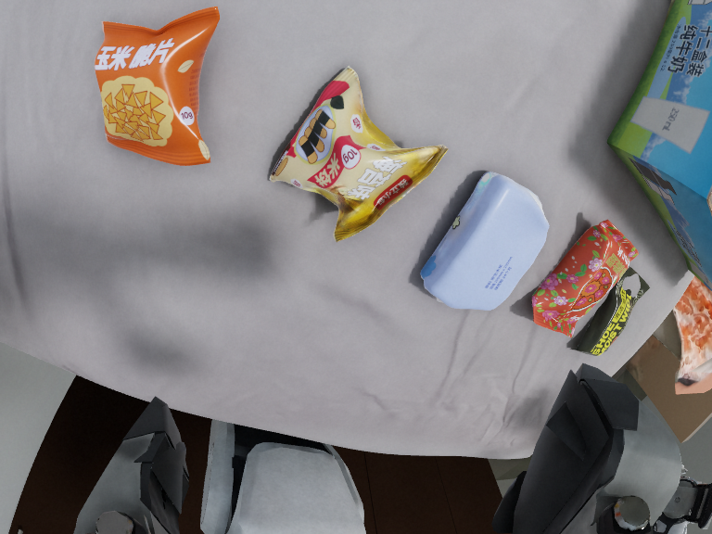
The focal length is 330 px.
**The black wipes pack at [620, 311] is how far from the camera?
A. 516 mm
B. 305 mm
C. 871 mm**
B

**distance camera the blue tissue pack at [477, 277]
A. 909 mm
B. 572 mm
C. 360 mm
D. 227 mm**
D

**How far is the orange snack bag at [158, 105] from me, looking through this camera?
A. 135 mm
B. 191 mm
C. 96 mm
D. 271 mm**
A

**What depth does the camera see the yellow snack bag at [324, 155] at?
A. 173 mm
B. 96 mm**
A

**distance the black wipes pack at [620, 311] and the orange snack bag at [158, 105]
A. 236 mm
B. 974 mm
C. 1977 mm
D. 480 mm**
D

